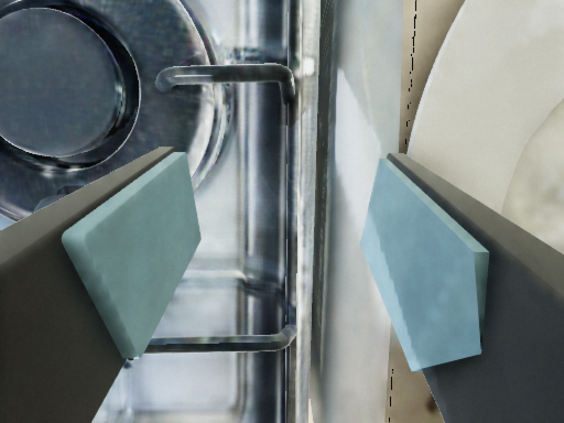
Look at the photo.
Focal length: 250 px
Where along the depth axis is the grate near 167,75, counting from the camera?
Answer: 107 millimeters
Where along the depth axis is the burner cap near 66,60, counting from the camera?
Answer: 114 millimeters
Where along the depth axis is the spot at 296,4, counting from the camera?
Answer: 122 millimeters
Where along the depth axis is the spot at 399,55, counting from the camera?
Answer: 81 millimeters
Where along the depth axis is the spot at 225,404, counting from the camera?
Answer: 167 millimeters
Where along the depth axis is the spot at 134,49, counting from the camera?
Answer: 119 millimeters
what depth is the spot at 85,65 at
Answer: 114 millimeters
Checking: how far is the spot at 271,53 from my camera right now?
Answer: 138 millimeters
